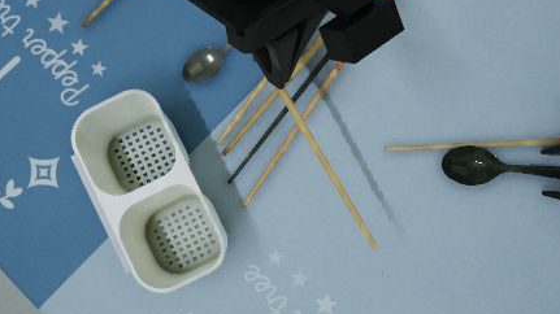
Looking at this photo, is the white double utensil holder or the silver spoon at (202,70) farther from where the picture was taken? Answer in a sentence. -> In terms of distance to the camera, between the white double utensil holder and the silver spoon at (202,70) the larger belongs to the silver spoon.
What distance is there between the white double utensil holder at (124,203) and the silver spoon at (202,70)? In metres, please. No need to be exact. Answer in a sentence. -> The distance separating the white double utensil holder at (124,203) and the silver spoon at (202,70) is roughly 0.17m.
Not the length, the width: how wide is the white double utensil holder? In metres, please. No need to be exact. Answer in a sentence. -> A grasp on the white double utensil holder requires a jaw opening of about 0.08m.
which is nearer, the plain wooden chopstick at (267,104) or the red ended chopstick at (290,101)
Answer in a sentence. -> For the plain wooden chopstick at (267,104) versus the red ended chopstick at (290,101), closer to the camera is the red ended chopstick.
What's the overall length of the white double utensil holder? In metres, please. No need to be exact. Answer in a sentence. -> Based on the photo, the length of the white double utensil holder is estimated at 0.16m.
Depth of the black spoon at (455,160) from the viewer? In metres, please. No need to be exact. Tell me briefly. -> The depth of the black spoon at (455,160) is 0.96m.
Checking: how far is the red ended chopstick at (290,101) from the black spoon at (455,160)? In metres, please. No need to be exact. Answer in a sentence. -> The estimated distance from the black spoon at (455,160) to the red ended chopstick at (290,101) is 0.23m.
